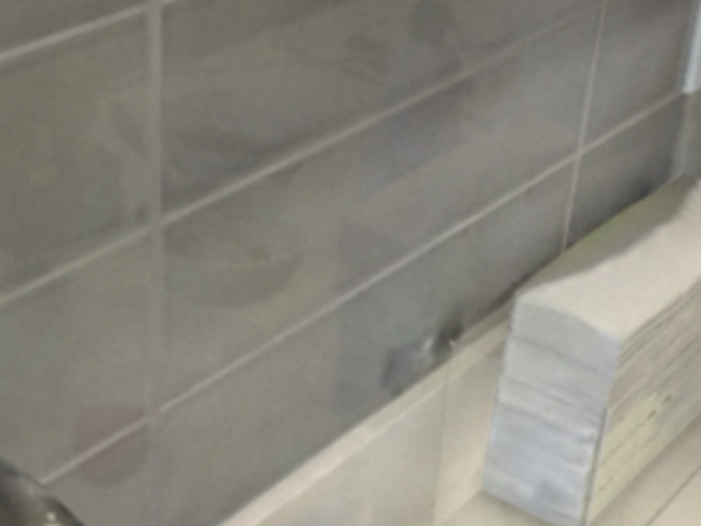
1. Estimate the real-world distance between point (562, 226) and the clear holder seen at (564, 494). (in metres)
approximately 0.219 m
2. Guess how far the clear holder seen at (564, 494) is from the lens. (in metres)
approximately 0.900 m
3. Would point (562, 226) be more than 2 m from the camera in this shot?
no
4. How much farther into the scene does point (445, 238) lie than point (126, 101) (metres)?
approximately 0.272 m
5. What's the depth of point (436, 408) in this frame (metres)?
approximately 0.958 m
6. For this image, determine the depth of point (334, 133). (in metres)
approximately 0.773 m
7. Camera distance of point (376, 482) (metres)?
approximately 0.927 m
